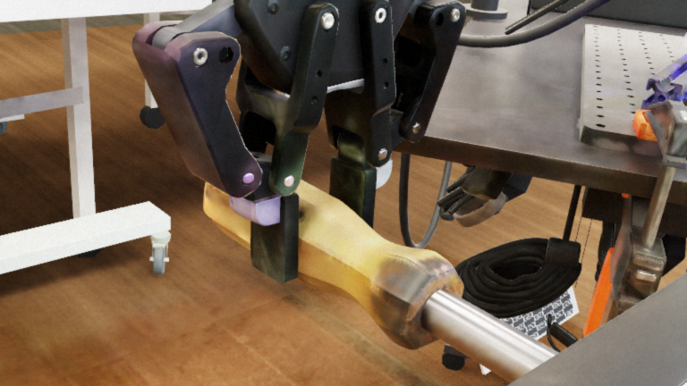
Of the spot at pixel x=291, y=112 and the spot at pixel x=408, y=30, nearest the camera position is the spot at pixel x=291, y=112.
Taking the spot at pixel x=296, y=6 as the reference, the spot at pixel x=597, y=0 is farther away by 461mm.
Of the pair the spot at pixel x=598, y=40 and the foosball rod at x=405, y=297, the one farther out is the spot at pixel x=598, y=40.
